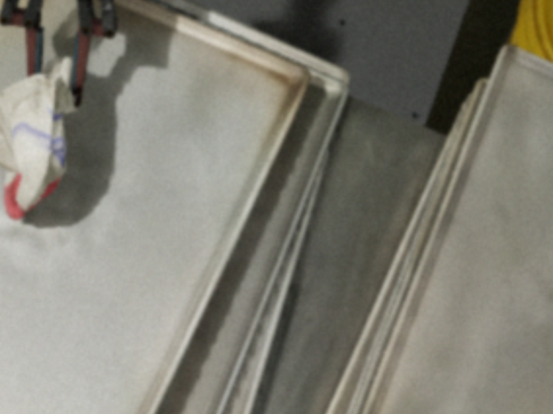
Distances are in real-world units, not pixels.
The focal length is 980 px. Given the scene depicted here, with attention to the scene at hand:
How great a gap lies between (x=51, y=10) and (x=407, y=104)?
0.746m

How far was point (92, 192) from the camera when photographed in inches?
34.32

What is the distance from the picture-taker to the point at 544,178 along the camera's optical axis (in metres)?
0.982

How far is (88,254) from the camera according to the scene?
2.790 feet

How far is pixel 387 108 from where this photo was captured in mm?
1545

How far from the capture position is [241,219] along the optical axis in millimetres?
879

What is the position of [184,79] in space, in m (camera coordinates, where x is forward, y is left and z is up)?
(0.930, 0.085, 0.120)

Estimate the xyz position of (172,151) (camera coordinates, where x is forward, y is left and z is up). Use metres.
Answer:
(0.900, 0.092, 0.051)

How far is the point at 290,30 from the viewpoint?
61.83 inches

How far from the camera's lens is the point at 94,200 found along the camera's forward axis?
34.23 inches

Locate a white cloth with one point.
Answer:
(32,147)

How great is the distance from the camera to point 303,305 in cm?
91.9

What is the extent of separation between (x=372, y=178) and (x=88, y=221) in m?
0.285

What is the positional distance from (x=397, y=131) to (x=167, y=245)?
0.929 ft

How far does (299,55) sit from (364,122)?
96 mm
